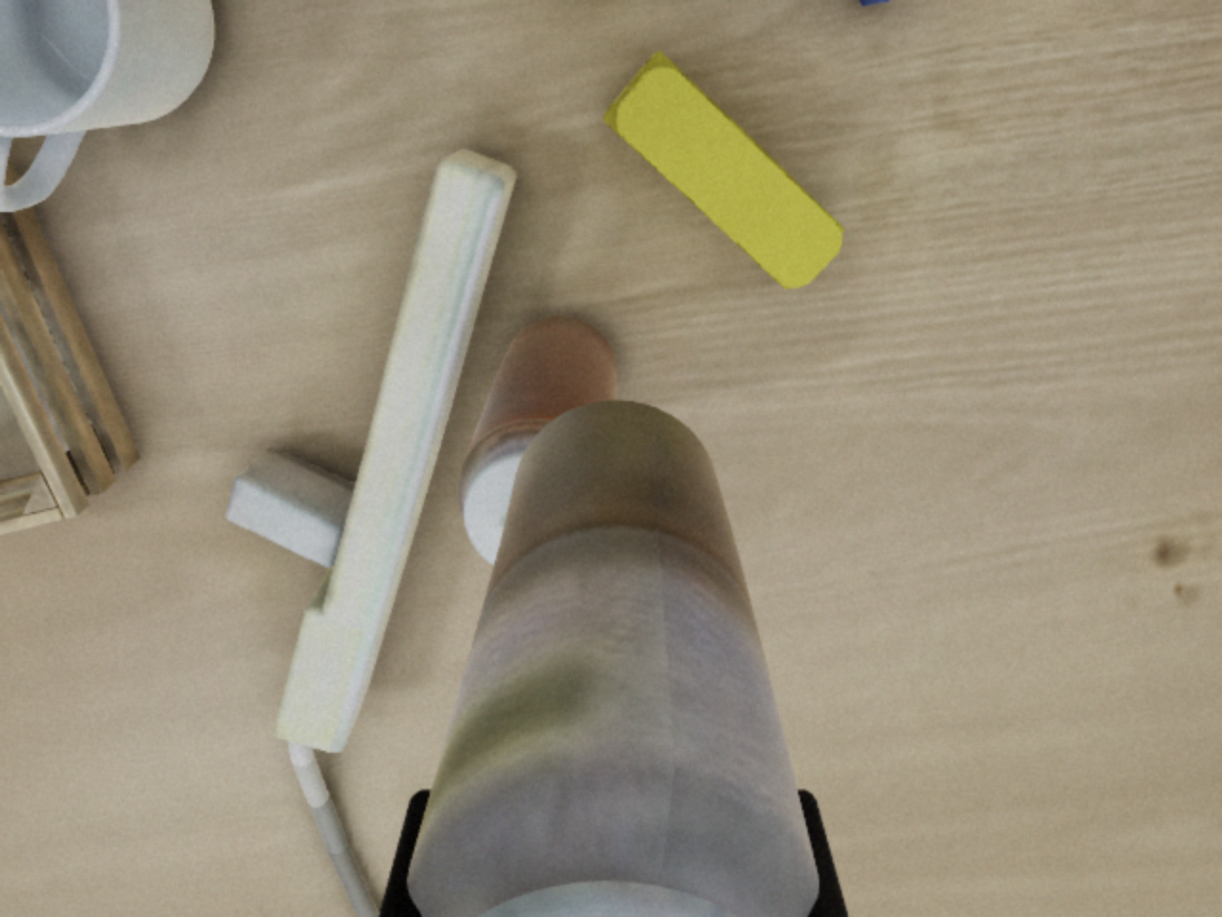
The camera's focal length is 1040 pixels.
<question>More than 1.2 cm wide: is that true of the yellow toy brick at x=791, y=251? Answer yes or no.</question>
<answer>yes</answer>
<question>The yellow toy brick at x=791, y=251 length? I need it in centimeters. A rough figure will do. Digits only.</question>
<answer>9</answer>
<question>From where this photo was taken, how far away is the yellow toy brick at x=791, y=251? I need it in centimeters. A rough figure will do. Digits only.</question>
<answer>37</answer>
